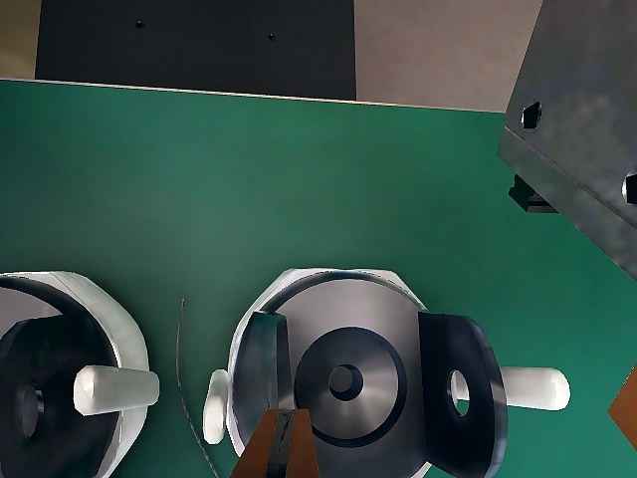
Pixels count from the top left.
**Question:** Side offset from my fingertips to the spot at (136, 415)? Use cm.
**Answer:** Left: 8.1 centimeters

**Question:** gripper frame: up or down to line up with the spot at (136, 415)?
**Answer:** Down

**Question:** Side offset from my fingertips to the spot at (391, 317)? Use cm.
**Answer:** Right: 4.6 centimeters

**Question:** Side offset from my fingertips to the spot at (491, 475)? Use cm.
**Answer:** Right: 7.4 centimeters

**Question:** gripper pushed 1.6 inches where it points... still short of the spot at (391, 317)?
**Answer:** Yep

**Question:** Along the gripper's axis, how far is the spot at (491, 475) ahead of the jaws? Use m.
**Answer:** About 0.026 meters

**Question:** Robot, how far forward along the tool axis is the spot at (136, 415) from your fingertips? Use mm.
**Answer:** About 87 millimeters

